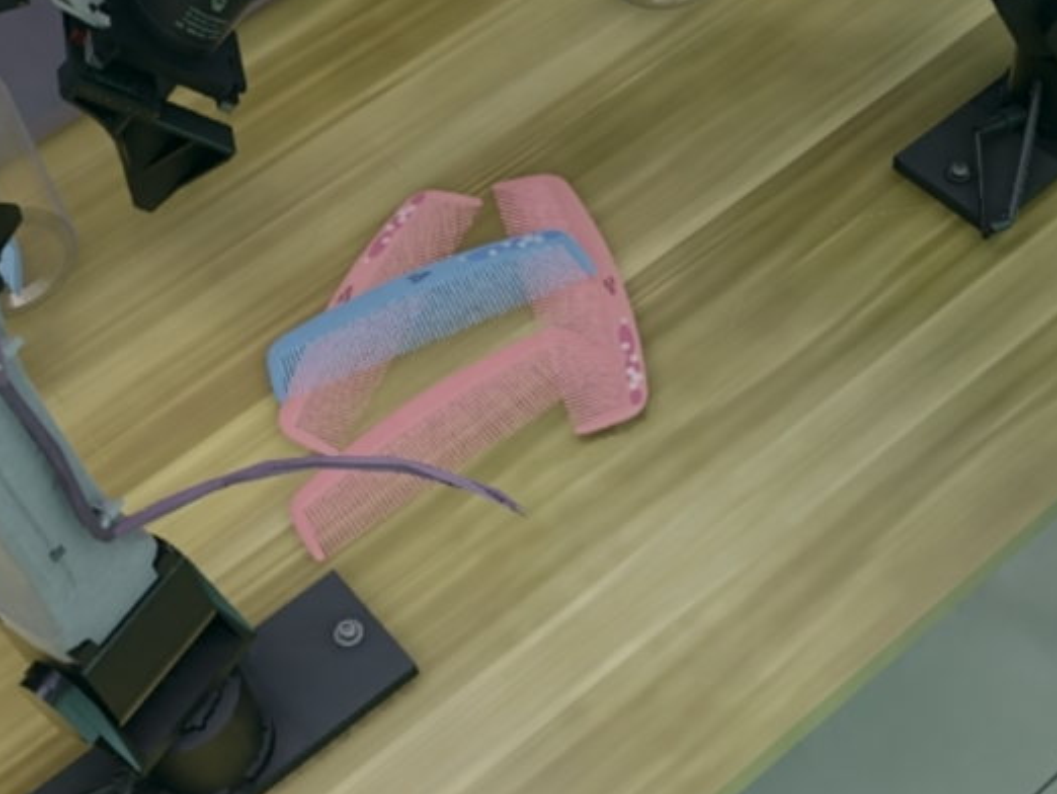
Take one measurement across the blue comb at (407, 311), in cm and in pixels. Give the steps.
Real size: about 19.4 cm
Endpoints: (269, 369), (576, 242)
Size in the image = sqrt((576 - 269)^2 + (369 - 242)^2) = 332 px
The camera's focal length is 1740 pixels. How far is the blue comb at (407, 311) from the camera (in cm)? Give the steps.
Depth = focal length * real size / size in the image = 1740 * 19.4 / 332 = 101.7 cm
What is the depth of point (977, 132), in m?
1.021
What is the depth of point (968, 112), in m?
1.051
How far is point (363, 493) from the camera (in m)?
0.953
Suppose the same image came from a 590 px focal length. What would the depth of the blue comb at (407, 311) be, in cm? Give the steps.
Depth = focal length * real size / size in the image = 590 * 19.4 / 332 = 34.5 cm
